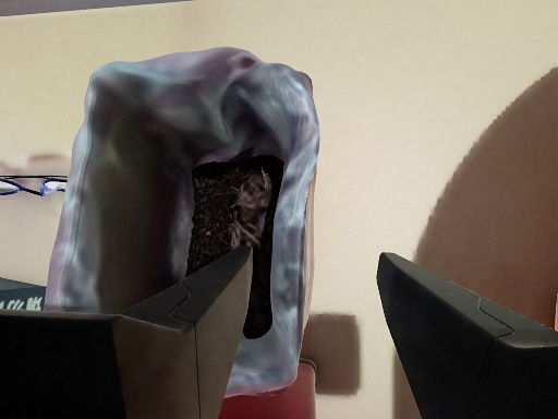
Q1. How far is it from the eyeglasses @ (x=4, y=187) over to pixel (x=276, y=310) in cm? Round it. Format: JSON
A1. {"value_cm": 32}

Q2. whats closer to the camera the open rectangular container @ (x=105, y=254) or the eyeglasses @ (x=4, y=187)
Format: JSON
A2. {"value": "open rectangular container"}

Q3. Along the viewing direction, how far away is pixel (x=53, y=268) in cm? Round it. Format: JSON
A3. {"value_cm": 13}

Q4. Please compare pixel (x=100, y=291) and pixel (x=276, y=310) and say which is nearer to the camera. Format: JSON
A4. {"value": "pixel (x=276, y=310)"}

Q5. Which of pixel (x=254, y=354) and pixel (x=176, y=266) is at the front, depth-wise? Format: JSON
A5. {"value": "pixel (x=254, y=354)"}

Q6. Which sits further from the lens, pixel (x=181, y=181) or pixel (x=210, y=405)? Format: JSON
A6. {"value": "pixel (x=181, y=181)"}

